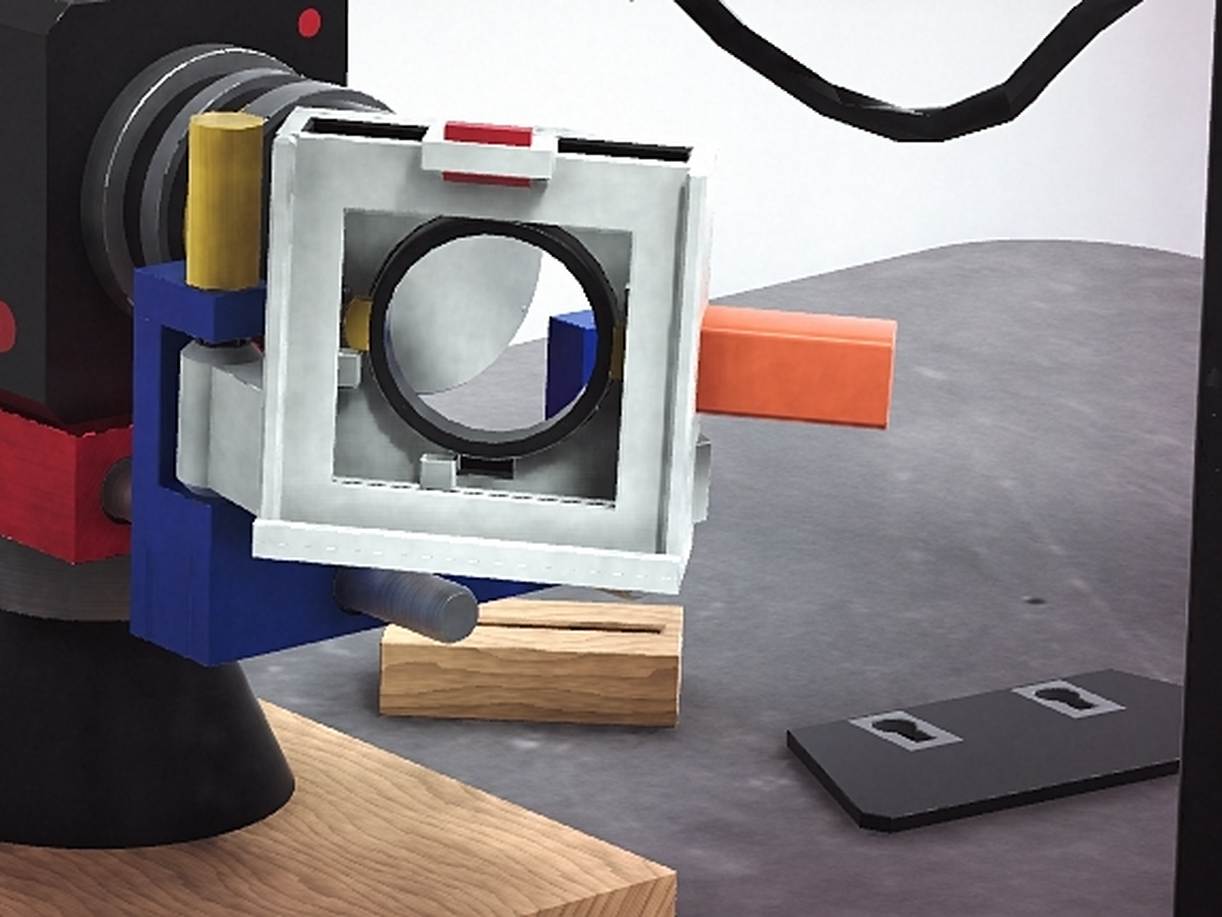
Query: Looking at the picture, what's the actual width of the pin near 236,213 (cm)? Tell me briefly.
Result: Around 1.4 centimetres across.
Query: If you measured the pin near 236,213 with a tape, what would you get along its longest side (cm)? Tell me briefly.
Result: close to 3.4 centimetres
Query: Distance from the pin near 236,213 to the housing near 268,412 (cm)? Answer in a sentence.
Result: I'd say 4.4 centimetres.
Query: Tell me the distance between the camera and the housing near 268,412. Use cm. Answer in a sentence.
Result: I'd say 94.7 centimetres.
